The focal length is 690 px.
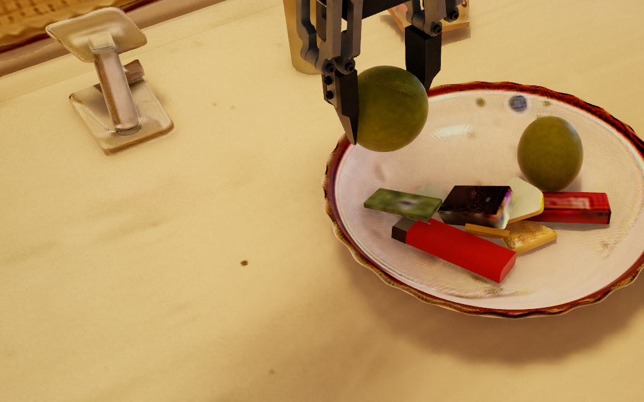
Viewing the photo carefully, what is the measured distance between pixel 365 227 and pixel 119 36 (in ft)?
0.953

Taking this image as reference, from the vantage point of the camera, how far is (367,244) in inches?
17.77

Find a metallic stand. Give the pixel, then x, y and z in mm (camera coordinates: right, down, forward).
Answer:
(114, 99), at (-179, -88, 591)

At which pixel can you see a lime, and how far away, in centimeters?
(397,106), 40.3 centimeters

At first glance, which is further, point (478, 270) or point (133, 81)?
point (133, 81)

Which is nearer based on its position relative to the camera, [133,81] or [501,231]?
[501,231]

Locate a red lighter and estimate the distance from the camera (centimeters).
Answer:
(499, 257), 42.9 centimeters

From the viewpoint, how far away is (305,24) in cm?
37.8

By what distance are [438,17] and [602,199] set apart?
17.4cm

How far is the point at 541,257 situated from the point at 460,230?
5.5 cm

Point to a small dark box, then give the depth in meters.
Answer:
(495, 208), 0.441 meters

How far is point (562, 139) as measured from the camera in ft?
1.492

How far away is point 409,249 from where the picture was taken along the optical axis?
18.12 inches

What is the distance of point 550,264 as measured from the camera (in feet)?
1.449

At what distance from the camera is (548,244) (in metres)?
0.455

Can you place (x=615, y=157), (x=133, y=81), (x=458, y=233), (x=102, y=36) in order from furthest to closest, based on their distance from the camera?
(x=133, y=81), (x=102, y=36), (x=615, y=157), (x=458, y=233)

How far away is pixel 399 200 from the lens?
0.479 metres

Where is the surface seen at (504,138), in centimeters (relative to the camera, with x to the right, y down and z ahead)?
(14.3, -4.9, 53.5)

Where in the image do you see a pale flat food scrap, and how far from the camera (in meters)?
(529, 193), 0.454 meters

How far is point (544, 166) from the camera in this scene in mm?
457

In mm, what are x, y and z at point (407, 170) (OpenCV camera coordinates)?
(65, -23, 523)

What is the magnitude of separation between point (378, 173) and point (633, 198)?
0.581ft

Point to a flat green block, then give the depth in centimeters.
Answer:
[387,205], 47.5 centimeters
